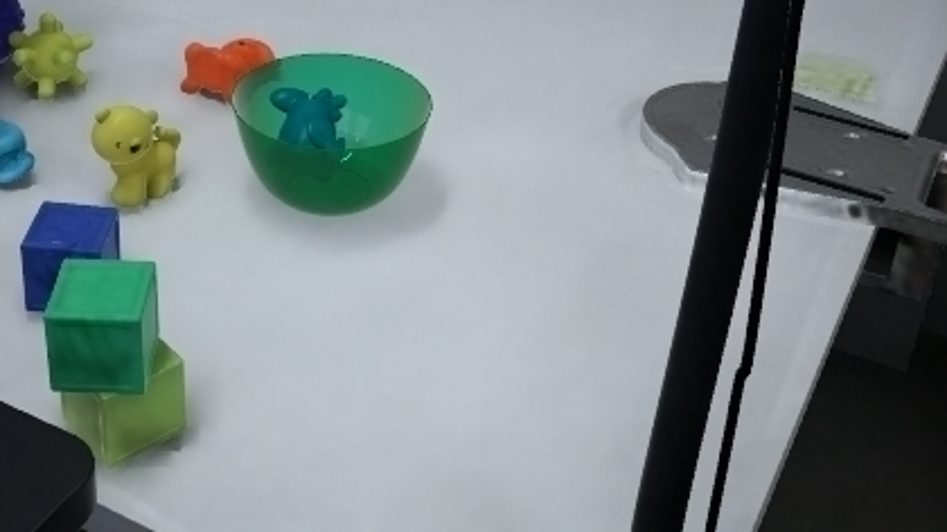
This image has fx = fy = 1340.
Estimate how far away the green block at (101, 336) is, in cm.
75.1
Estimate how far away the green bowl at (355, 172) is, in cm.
98.3
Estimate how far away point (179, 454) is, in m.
0.787
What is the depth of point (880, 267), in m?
1.064
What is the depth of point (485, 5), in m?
1.368
